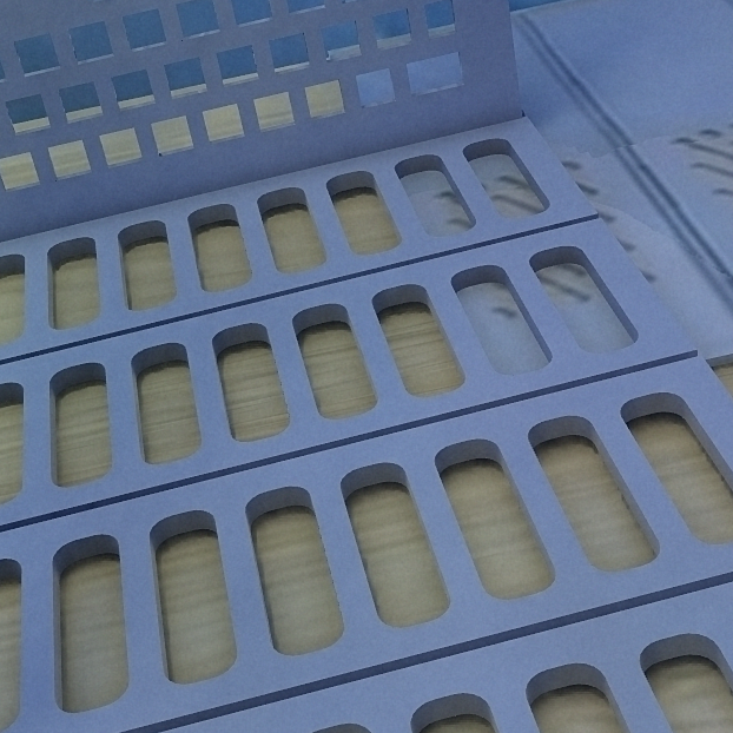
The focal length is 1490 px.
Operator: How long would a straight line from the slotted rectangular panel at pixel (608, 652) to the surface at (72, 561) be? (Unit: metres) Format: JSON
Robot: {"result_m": 0.136}
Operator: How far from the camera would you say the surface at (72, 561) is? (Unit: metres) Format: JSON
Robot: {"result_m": 0.362}
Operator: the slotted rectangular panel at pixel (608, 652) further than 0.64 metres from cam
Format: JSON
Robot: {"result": false}
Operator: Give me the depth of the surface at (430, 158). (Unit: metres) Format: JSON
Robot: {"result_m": 0.503}
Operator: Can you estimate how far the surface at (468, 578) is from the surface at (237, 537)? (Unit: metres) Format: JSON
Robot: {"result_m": 0.059}
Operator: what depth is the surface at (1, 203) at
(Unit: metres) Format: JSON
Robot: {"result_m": 0.495}
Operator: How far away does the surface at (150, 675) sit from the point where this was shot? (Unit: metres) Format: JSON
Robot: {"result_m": 0.317}
